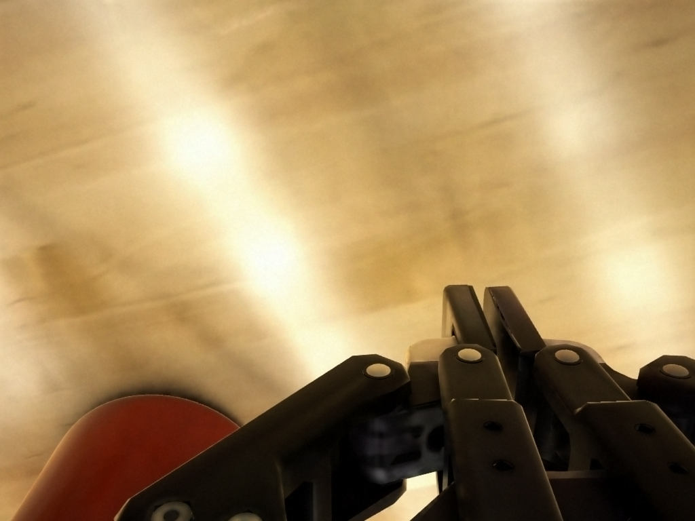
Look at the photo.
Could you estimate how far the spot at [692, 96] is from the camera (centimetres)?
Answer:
17.8 centimetres.
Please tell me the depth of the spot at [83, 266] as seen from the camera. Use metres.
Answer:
0.204 metres.
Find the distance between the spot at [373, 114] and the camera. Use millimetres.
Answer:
182 millimetres.
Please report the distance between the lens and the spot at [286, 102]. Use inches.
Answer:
7.1 inches.
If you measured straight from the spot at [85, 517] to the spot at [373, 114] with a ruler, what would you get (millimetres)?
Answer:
137 millimetres.
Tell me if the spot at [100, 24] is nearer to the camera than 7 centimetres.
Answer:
No.
